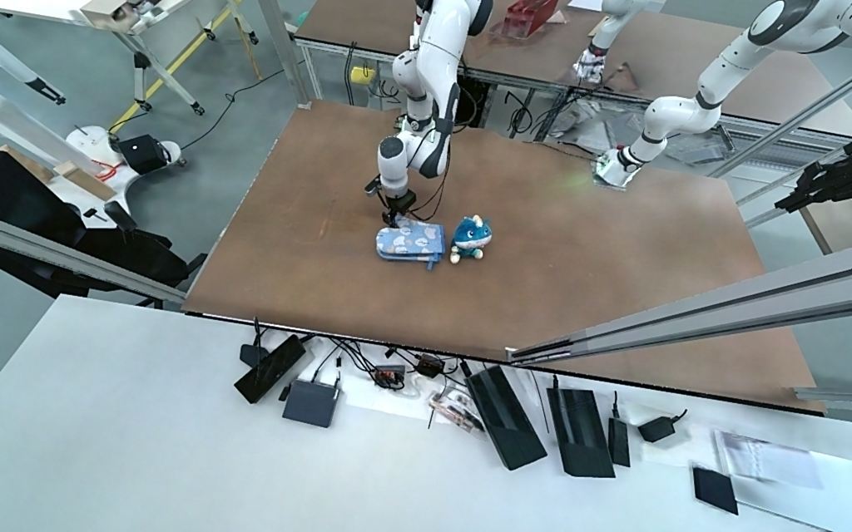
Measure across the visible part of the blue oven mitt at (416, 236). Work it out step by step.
Actual size ≈ 26.2 cm
Endpoints: (378, 232), (444, 240)
Size in pixels = √((444 - 378)² + (240 - 232)²) = 66 px
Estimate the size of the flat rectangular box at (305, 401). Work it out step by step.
Actual size ≈ 15.2 cm
Endpoints: (287, 397), (335, 409)
Size in pixels = √((335 - 287)² + (409 - 397)²) = 49 px
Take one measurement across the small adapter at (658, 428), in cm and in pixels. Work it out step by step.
Actual size ≈ 11.3 cm
Endpoints: (641, 436), (672, 422)
Size in pixels = √((672 - 641)² + (436 - 422)²) = 34 px
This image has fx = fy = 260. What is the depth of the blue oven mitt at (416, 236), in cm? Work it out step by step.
Depth = focal length · actual size / size in pixels = 260 · 26.2 / 66 = 103.2 cm
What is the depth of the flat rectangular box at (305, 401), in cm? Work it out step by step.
Depth = focal length · actual size / size in pixels = 260 · 15.2 / 49 = 80.7 cm
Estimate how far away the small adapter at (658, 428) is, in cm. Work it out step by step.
Depth = focal length · actual size / size in pixels = 260 · 11.3 / 34 = 86.4 cm
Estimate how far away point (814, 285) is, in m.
0.246
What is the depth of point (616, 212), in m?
1.230
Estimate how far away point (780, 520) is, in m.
0.797
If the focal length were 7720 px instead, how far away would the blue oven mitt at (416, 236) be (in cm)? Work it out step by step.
Depth = focal length · actual size / size in pixels = 7720 · 26.2 / 66 = 3064.6 cm
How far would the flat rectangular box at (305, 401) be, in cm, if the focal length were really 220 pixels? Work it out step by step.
Depth = focal length · actual size / size in pixels = 220 · 15.2 / 49 = 68.2 cm
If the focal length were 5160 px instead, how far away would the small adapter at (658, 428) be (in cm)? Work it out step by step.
Depth = focal length · actual size / size in pixels = 5160 · 11.3 / 34 = 1714.9 cm
